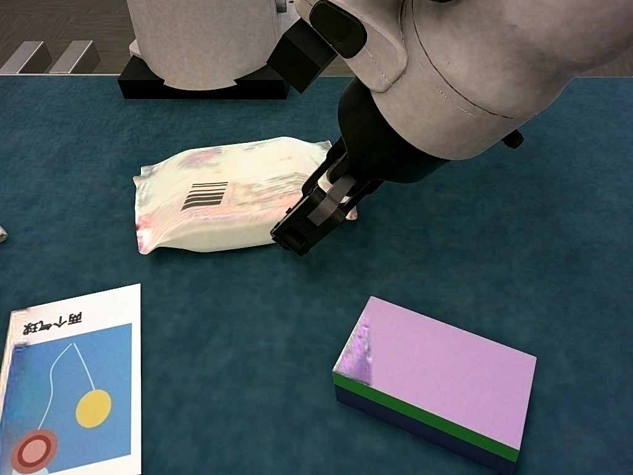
Q: Estimate depth: the surface at (494,65). A rough figure will do.
A: Its depth is about 26 centimetres.
Q: Depth reading at the surface at (318,159)? A rough figure will do.
A: Close to 50 centimetres.
Q: How far away from the viewer does the surface at (266,59) sit? A rough figure will do.
A: Approximately 60 centimetres.
Q: The surface at (73,52) is less than 40 centimetres from camera, true?
A: no
Q: Let me know the depth of the surface at (161,33). A rough figure will do.
A: That's 57 centimetres.
